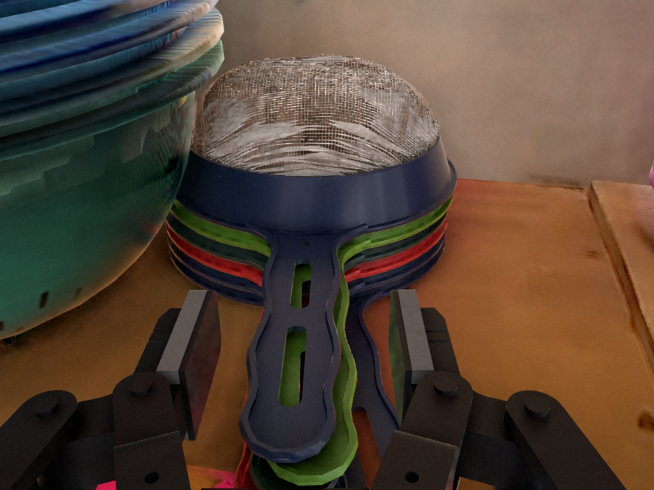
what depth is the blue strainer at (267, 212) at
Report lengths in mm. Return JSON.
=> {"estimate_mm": 267}
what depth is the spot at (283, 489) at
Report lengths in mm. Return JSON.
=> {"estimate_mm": 168}
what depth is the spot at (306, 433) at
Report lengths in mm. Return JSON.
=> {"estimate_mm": 166}
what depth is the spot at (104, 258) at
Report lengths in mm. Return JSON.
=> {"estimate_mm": 231}
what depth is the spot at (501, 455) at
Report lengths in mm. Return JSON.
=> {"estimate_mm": 131}
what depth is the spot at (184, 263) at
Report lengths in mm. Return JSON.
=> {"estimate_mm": 300}
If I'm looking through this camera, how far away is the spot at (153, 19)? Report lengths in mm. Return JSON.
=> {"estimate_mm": 196}
